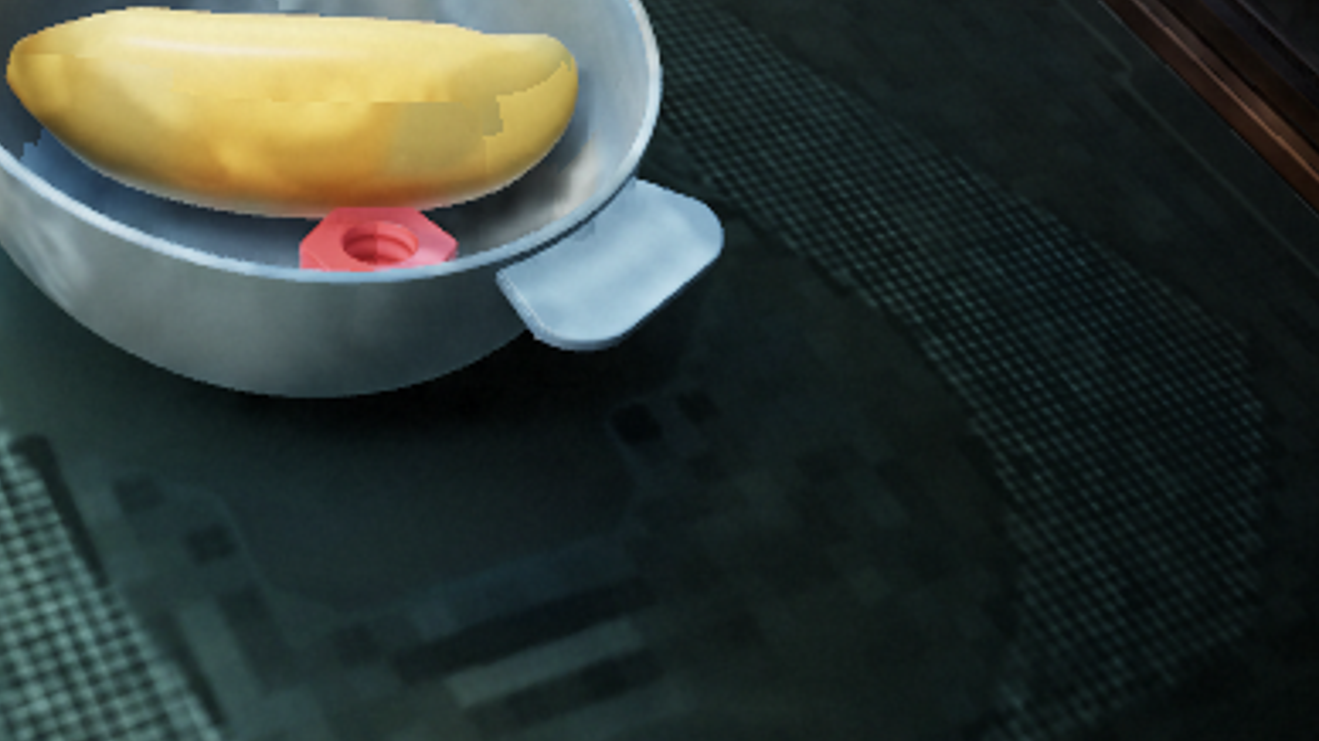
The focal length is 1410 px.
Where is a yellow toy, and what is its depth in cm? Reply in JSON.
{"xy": [460, 117], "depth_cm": 24.5}
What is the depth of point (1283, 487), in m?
0.292
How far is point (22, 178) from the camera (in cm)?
19.2
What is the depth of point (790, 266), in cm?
29.5
